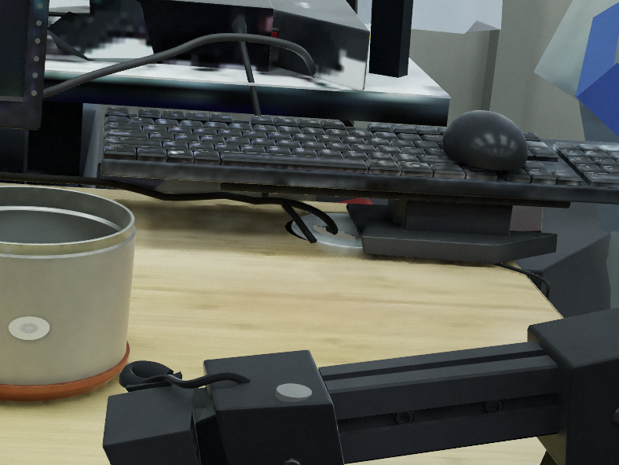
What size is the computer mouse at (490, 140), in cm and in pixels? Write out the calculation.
True size ≈ 6.4 cm
Edges: (444, 131), (527, 148)
Size in the image = √((527 - 444)² + (148 - 131)²) = 85 px
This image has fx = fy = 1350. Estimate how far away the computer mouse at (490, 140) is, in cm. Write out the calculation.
Distance from the camera = focal length · true size / size in the image = 1350 · 6.4 / 85 = 101.6 cm
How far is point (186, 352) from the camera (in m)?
0.775
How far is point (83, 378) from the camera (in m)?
0.697
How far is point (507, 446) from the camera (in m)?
0.684
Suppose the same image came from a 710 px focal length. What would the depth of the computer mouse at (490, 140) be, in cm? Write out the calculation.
Distance from the camera = focal length · true size / size in the image = 710 · 6.4 / 85 = 53.5 cm
